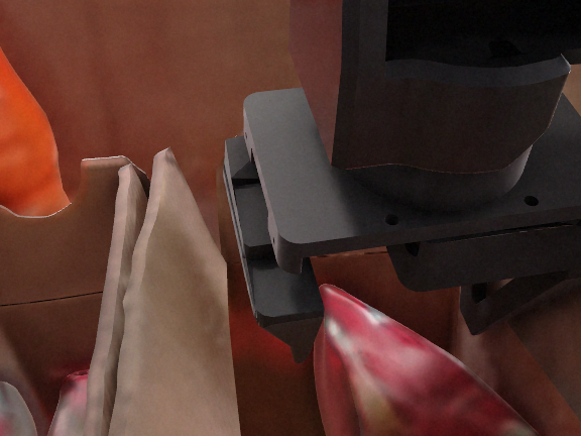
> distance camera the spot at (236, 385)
35.4 cm.
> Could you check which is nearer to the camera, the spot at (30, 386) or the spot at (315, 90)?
The spot at (315, 90).
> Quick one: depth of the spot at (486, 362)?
30.8 cm.
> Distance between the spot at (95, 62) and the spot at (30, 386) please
16.9 cm.
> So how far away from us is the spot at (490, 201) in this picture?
20.5 cm.
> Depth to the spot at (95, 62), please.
38.4 cm.
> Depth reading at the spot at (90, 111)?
39.4 cm.
